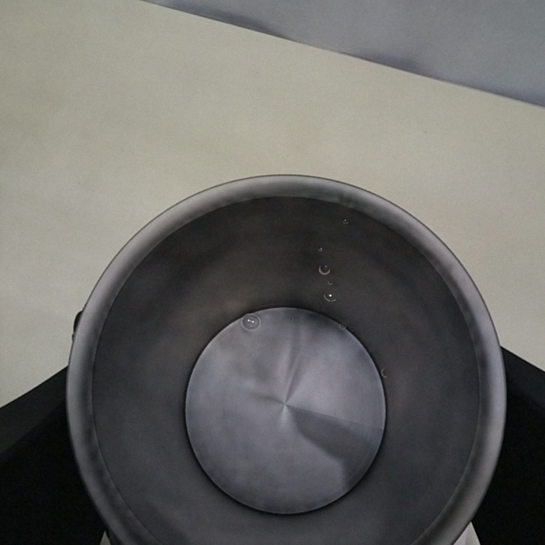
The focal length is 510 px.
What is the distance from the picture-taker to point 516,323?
1.270 ft

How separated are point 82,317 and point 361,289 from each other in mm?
69

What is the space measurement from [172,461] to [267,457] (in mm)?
32

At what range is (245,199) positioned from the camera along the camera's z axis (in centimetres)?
9.3

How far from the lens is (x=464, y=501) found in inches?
2.90

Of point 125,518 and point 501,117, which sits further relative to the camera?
point 501,117

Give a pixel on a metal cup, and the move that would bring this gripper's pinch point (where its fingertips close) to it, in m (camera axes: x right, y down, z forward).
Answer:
(213,400), offset (-0.020, 0.017, 0.026)

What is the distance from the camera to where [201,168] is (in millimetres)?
439

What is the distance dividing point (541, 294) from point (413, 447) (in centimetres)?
33.2

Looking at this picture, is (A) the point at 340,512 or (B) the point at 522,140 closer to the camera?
(A) the point at 340,512

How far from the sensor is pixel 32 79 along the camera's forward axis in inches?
18.71

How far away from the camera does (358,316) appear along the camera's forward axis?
0.465ft

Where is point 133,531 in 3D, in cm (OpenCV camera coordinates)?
(-2.0, 3.8, 7.4)

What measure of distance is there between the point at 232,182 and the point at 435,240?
37mm

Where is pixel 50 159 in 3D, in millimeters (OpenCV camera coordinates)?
(-195, -100, 445)

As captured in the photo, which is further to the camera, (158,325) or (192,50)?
(192,50)

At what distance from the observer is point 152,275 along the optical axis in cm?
9.8

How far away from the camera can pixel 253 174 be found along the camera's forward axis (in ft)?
1.430
